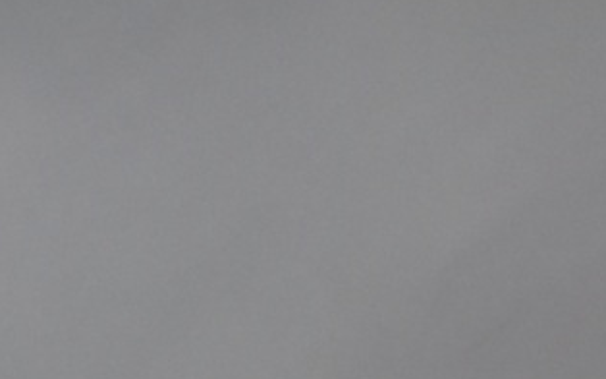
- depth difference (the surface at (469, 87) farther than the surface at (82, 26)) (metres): 0.06
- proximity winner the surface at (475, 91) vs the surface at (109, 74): surface at (109, 74)
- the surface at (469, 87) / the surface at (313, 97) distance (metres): 0.04
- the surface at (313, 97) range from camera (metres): 0.23
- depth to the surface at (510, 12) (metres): 0.24
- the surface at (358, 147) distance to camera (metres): 0.25
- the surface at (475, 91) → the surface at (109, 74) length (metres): 0.08
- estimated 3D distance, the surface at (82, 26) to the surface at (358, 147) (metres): 0.07
